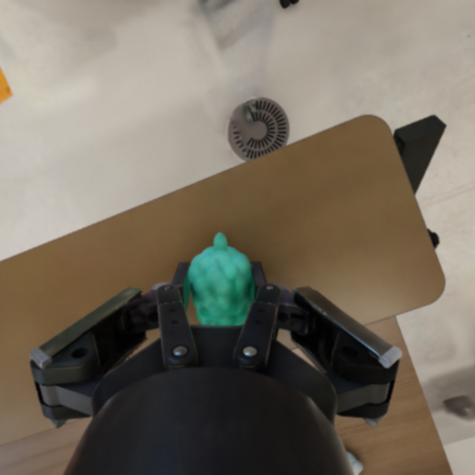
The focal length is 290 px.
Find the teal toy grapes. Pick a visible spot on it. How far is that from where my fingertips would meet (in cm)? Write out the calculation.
Where the fingertips would meet: pixel (220, 274), depth ≈ 20.6 cm
Teal toy grapes: pixel (217, 282), depth ≈ 17.1 cm
Forward = object depth - fingertip depth = 17.1 - 20.6 = -3.5 cm
Right of the fingertips ≈ -0.1 cm
Down from the fingertips ≈ 0.0 cm
Total distance = √(forward² + right² + down²) = √((-3.5)² + (-0.1)² + 0.0²) = 3.5 cm
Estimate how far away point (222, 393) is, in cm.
6.4
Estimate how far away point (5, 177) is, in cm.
111.1
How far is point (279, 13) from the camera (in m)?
0.990
